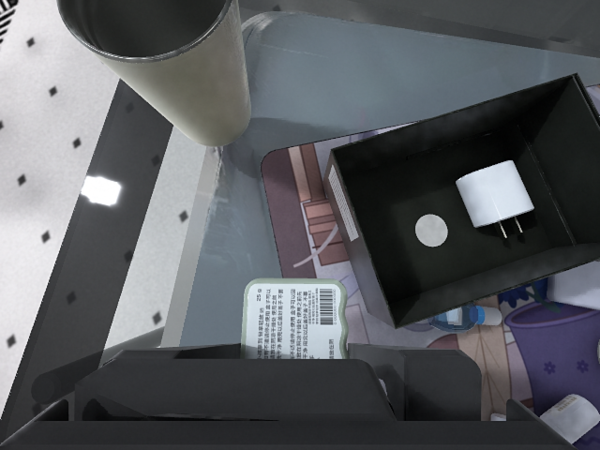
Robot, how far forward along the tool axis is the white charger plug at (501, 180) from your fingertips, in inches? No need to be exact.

3 inches

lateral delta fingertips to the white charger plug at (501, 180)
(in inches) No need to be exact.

6 inches right

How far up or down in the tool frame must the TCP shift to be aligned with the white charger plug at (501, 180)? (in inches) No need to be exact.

4 inches up

